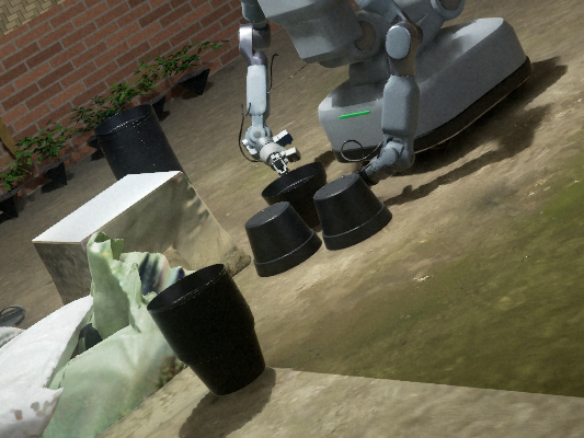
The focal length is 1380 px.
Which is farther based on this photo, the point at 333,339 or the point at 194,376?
the point at 194,376

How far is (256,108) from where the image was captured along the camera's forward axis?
186.45 inches

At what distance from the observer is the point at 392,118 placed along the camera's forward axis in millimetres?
4148

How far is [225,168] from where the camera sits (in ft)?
18.982

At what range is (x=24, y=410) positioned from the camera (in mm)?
3553

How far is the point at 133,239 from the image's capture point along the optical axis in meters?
4.202

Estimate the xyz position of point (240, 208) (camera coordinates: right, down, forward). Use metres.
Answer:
(-0.189, -0.038, 5.062)

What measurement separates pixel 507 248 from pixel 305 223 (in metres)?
0.900

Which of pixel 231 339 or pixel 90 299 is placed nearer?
pixel 231 339

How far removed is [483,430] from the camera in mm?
2664

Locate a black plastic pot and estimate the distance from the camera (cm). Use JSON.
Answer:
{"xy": [275, 244], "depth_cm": 413.4}

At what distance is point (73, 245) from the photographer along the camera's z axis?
416.7cm

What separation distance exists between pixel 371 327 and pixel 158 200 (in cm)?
108.6

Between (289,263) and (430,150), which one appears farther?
(430,150)

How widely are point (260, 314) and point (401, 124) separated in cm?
73.4

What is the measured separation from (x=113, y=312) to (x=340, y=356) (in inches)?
31.54

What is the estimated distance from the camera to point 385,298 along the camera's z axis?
11.639 ft

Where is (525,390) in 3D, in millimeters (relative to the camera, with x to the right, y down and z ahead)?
(460, 338, 2732)
